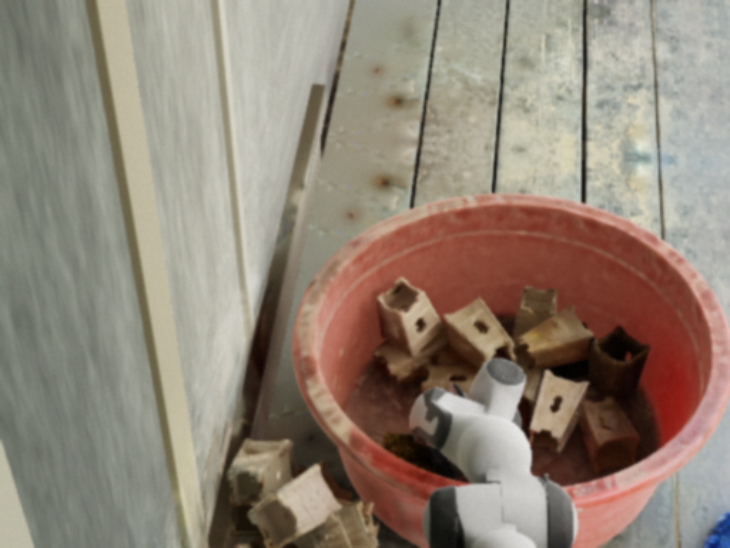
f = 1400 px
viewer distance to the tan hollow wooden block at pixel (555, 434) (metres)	2.6
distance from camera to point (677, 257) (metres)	2.6
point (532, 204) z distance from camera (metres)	2.7
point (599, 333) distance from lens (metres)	2.8
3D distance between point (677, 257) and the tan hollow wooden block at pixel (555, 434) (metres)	0.4
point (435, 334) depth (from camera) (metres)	2.7
